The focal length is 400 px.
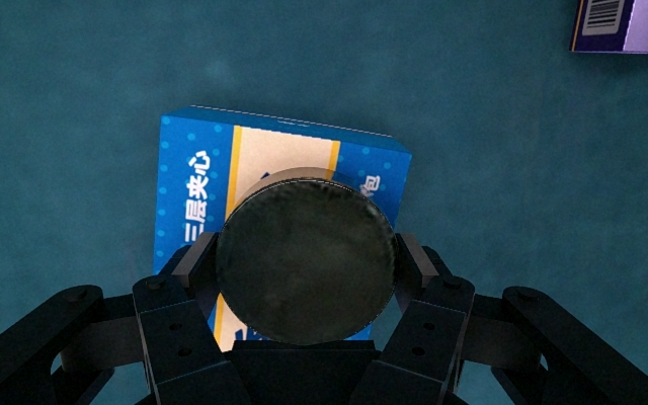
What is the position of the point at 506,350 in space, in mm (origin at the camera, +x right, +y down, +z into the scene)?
(48, 39, 105)

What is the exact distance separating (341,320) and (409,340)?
7.0 centimetres

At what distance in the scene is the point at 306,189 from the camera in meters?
0.131

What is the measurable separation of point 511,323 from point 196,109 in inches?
5.57

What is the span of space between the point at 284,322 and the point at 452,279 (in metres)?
0.065

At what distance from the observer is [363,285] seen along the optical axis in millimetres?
142

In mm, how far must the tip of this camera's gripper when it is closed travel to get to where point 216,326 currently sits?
55

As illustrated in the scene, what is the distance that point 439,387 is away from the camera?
0.064 m

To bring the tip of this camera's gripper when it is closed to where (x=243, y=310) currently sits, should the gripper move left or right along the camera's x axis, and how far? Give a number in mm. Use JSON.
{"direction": "left", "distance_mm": 23}

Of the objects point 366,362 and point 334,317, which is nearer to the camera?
point 366,362

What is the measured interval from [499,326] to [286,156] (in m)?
0.092

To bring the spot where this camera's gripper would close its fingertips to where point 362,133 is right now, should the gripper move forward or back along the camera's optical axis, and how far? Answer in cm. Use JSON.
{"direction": "forward", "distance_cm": 3.0}

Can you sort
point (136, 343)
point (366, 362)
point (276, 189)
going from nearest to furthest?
point (366, 362) < point (136, 343) < point (276, 189)

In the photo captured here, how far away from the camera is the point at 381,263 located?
0.140 m

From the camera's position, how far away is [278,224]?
135mm

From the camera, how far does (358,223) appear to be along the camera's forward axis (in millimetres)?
135

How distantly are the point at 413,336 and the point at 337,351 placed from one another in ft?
0.054

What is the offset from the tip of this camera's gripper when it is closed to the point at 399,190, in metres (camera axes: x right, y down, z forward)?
(0.036, -0.025, 0.004)

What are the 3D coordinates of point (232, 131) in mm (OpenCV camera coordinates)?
(-34, -26, 148)

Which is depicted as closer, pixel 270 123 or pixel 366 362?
pixel 366 362

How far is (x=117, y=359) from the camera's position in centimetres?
10.5

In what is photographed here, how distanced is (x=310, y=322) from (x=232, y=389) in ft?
0.281

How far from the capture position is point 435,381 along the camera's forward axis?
0.066m

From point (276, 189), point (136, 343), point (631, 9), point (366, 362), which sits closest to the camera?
point (366, 362)

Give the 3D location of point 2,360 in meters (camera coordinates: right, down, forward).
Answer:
(-0.063, 0.031, 0.079)

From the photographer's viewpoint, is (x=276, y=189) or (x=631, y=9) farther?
(x=631, y=9)

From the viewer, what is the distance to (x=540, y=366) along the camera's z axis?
109mm
